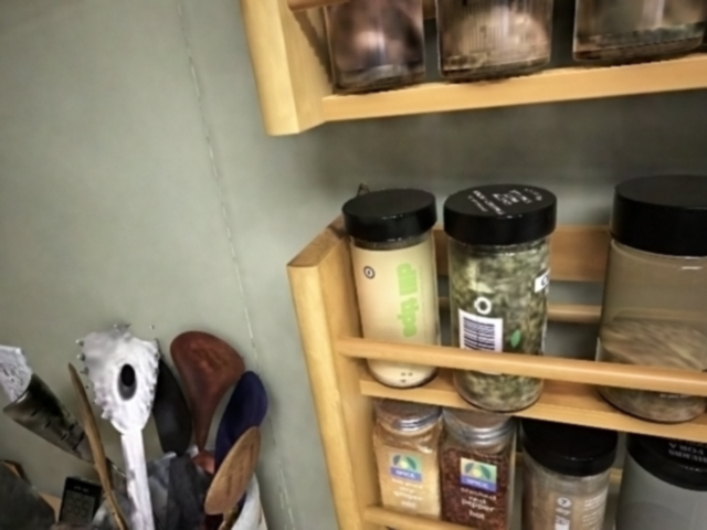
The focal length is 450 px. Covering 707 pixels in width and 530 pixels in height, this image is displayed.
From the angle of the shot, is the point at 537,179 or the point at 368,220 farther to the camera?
the point at 537,179

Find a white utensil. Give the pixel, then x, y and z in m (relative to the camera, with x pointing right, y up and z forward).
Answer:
[106, 357], at (-0.230, -0.086, 0.421)

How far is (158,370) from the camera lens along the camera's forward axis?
1.363ft

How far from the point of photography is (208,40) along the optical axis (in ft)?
0.925

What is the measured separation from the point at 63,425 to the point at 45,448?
23.5 centimetres

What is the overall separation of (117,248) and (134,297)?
0.156 ft

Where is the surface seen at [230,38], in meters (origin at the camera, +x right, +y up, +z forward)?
(-0.075, 0.139, 0.276)

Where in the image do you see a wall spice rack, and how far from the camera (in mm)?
[302, 64], 189 mm

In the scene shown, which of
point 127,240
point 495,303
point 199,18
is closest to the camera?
point 495,303

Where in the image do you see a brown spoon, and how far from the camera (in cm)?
[207, 361], 39.3 cm

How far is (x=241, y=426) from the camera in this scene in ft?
1.256

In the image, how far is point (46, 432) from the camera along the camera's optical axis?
0.424 metres

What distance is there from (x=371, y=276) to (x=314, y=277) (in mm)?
33

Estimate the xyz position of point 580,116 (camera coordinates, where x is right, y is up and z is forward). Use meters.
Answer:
(0.116, 0.076, 0.230)

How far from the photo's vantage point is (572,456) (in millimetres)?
230

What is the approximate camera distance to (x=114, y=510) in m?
0.377

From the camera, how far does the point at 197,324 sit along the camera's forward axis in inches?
15.51

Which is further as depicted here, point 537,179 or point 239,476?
point 239,476

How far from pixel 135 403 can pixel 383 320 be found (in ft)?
0.961

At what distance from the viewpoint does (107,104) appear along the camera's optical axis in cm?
32.9
